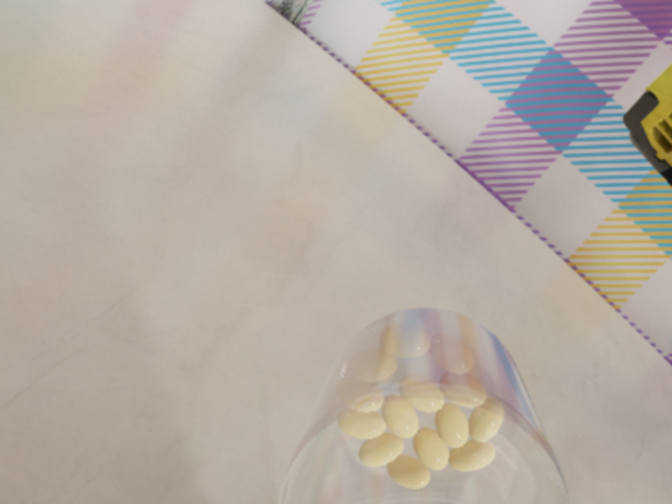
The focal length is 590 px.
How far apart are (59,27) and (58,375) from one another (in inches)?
10.73

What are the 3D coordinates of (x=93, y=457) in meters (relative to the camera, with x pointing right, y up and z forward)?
(-0.079, -0.064, 0.170)

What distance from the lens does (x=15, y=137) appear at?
254mm

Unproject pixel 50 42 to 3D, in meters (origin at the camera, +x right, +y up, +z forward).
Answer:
(-0.186, 0.134, 0.333)

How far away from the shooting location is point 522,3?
0.60 meters

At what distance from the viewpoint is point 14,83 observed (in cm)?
28.2

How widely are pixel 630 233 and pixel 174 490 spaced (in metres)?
0.59

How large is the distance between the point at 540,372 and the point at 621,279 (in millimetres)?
319

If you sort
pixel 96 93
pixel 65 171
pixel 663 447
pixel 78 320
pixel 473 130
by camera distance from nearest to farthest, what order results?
pixel 78 320, pixel 65 171, pixel 96 93, pixel 663 447, pixel 473 130

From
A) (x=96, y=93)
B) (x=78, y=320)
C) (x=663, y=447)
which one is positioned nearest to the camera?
(x=78, y=320)

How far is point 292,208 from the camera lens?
353 millimetres

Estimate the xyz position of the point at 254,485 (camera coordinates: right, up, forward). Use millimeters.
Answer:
(-31, -82, 196)

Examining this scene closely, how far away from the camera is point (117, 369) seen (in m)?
0.20

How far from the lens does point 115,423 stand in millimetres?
184

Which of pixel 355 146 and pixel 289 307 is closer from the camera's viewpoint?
pixel 289 307

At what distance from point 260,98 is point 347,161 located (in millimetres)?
85

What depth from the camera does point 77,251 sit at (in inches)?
9.04

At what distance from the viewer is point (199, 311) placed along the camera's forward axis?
0.808 feet

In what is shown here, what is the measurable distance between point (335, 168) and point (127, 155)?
6.78 inches

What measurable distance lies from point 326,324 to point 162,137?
0.15 m

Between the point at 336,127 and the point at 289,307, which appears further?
the point at 336,127

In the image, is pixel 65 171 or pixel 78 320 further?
pixel 65 171

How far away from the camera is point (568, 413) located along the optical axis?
0.36 m
